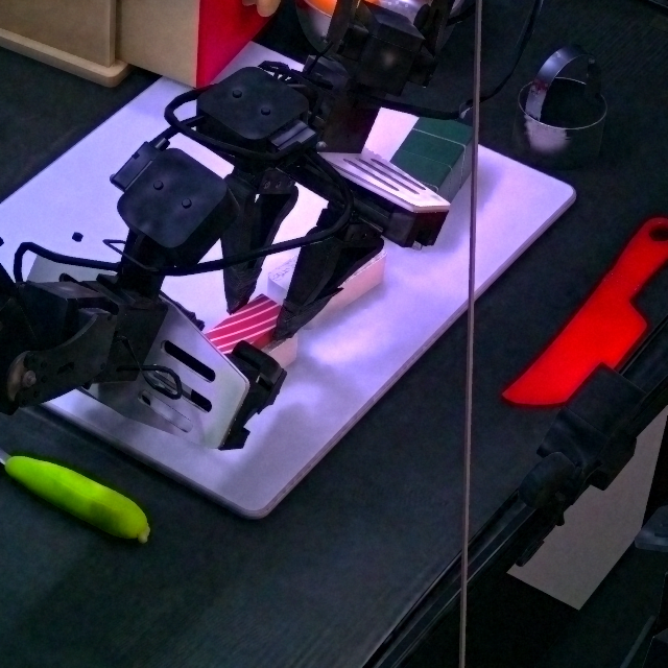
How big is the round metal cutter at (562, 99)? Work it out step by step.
Actual size ≈ 8.3 cm
Edge pixels: (552, 170), (571, 43)
Size in the image = √((571 - 552)² + (170 - 43)²) = 128 px
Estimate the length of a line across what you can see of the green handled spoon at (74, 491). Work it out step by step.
Actual size ≈ 2.1 cm
Edge pixels: (65, 510), (82, 476)
Size in the image = √((82 - 65)² + (510 - 476)²) = 38 px
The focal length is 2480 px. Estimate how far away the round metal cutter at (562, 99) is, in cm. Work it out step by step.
Depth = focal length × actual size / size in the image = 2480 × 8.3 / 128 = 160.8 cm
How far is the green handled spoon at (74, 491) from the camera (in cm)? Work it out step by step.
Depth = focal length × actual size / size in the image = 2480 × 2.1 / 38 = 137.1 cm
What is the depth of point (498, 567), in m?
1.36
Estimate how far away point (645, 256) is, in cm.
154.0
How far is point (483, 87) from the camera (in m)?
1.67
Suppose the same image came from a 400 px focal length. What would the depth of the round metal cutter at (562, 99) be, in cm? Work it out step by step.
Depth = focal length × actual size / size in the image = 400 × 8.3 / 128 = 25.9 cm
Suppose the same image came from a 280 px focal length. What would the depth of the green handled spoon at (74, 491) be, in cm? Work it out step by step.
Depth = focal length × actual size / size in the image = 280 × 2.1 / 38 = 15.5 cm
